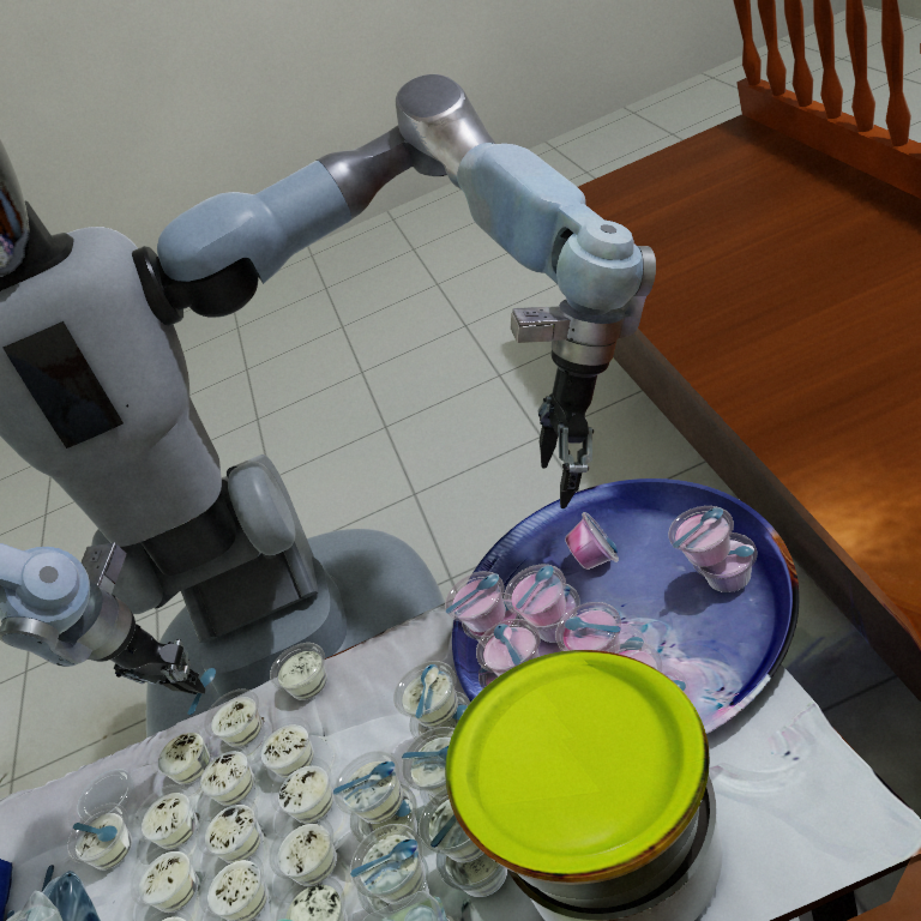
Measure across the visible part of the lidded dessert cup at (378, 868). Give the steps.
Physical span ≈ 8.0 cm
Opposite edges: (352, 881), (423, 848)
Span in the image = sqrt((423 - 352)^2 + (881 - 848)^2) = 78 px
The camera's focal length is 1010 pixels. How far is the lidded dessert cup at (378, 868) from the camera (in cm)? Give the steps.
Depth = focal length * physical span / span in the image = 1010 * 8.0 / 78 = 103.6 cm
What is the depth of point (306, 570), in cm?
167.8
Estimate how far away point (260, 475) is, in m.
1.464
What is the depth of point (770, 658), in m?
1.166
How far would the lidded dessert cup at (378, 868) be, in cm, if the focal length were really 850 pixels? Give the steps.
Depth = focal length * physical span / span in the image = 850 * 8.0 / 78 = 87.2 cm
